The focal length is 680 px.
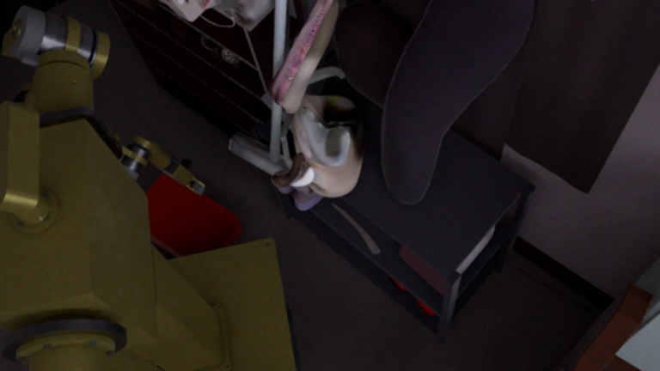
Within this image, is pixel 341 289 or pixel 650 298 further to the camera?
pixel 341 289

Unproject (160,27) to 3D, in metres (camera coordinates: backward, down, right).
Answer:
(-1.987, -0.459, -0.494)

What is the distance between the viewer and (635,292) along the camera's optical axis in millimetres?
1223

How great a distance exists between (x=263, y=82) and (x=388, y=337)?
846mm

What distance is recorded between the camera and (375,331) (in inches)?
80.26

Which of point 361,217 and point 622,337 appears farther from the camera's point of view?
point 361,217

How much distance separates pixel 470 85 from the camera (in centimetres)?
128.1

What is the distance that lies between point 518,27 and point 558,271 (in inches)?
40.65

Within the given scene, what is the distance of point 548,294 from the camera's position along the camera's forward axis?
6.677ft

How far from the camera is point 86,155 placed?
41.70 inches

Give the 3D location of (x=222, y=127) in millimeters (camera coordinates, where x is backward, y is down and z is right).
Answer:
(-2392, -203, -378)

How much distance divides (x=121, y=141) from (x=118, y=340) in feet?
4.940

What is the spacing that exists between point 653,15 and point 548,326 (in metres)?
1.168

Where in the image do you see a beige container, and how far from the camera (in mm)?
(337, 142), 1461 mm

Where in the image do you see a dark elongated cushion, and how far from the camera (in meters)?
(466,61), 1.258 meters

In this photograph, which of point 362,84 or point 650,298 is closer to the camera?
point 650,298

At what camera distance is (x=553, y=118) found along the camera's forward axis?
4.688 ft

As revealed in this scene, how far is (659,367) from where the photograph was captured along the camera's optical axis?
1362mm

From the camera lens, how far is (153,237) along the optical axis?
2.143 m

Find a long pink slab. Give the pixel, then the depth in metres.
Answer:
(292, 74), 1.408 metres
